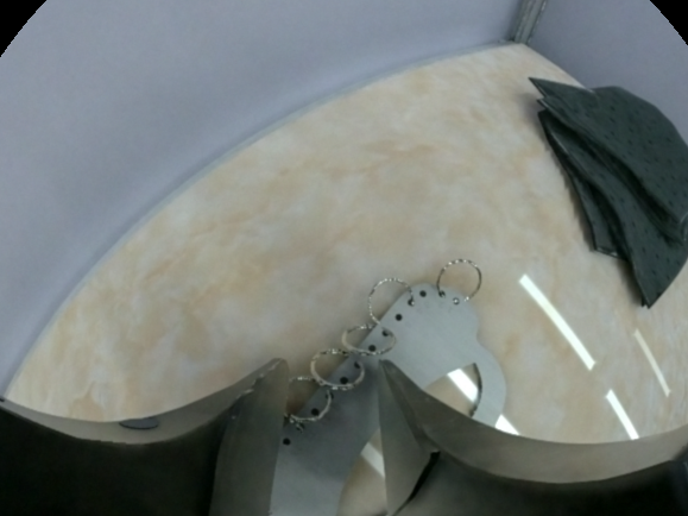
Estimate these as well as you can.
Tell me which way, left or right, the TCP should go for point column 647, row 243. right
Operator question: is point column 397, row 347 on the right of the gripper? Yes.
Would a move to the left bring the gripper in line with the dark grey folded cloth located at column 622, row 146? No.
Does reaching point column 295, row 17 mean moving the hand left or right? Confirmed: left.
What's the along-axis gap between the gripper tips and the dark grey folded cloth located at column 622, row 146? The dark grey folded cloth located at column 622, row 146: 0.127 m.
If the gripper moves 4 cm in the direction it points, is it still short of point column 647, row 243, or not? Yes.
